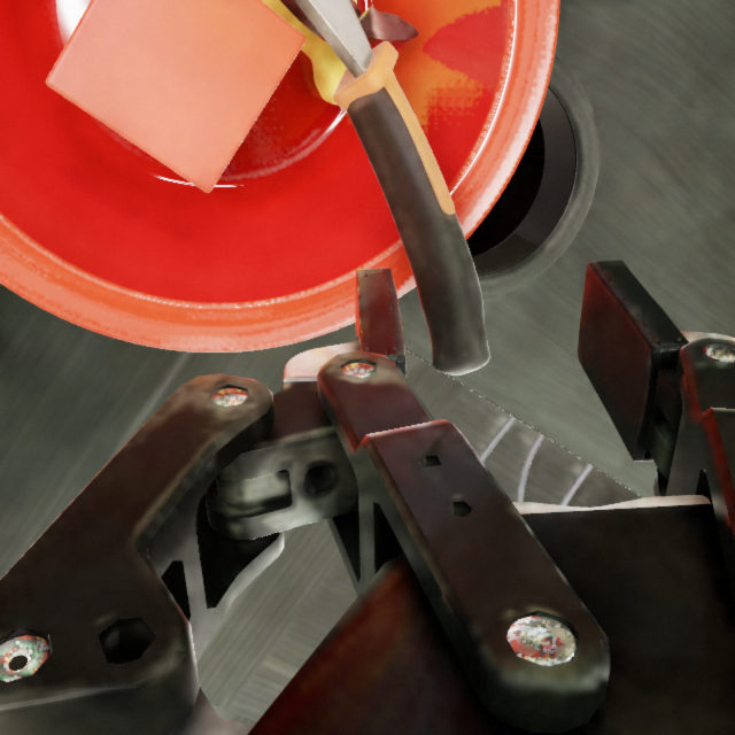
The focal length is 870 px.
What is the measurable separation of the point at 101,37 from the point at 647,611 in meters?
0.18

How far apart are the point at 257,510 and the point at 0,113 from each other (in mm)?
163

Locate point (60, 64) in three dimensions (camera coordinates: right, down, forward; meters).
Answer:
(-0.074, -0.073, 0.210)

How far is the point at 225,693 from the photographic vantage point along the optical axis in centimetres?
123.7

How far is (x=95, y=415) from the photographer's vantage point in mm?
1049

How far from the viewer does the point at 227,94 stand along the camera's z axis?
0.727 feet

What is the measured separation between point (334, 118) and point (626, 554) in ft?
0.68

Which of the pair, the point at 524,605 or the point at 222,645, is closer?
the point at 524,605

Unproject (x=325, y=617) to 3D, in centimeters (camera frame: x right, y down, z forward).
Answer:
(-5.9, 35.1, 122.9)

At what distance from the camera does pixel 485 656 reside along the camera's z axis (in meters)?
0.07

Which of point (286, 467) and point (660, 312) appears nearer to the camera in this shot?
point (286, 467)

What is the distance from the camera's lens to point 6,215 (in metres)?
0.22

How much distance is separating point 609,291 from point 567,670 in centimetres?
9.4

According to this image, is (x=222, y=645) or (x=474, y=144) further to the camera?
(x=222, y=645)

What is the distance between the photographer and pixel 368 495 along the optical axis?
0.345 ft

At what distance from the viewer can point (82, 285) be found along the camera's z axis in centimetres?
22.7

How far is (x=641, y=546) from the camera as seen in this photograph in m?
0.10

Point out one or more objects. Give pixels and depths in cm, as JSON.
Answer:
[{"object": "red block", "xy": [157, 94], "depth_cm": 21.8}, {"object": "pliers", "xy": [441, 262], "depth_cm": 22.6}]
